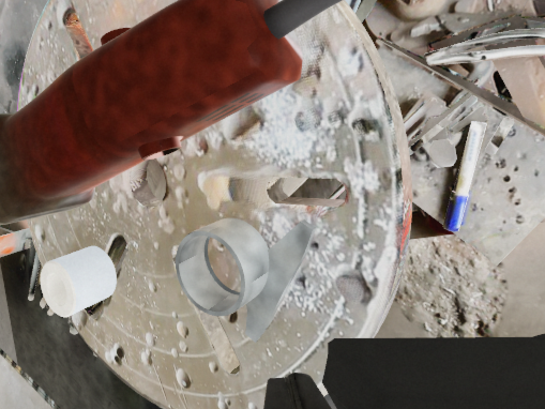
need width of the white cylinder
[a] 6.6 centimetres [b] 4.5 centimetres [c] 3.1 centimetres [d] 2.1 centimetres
b
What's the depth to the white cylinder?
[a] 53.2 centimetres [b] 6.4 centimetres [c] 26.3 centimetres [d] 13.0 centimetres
c
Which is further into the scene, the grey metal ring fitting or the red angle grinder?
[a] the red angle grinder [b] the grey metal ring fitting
b
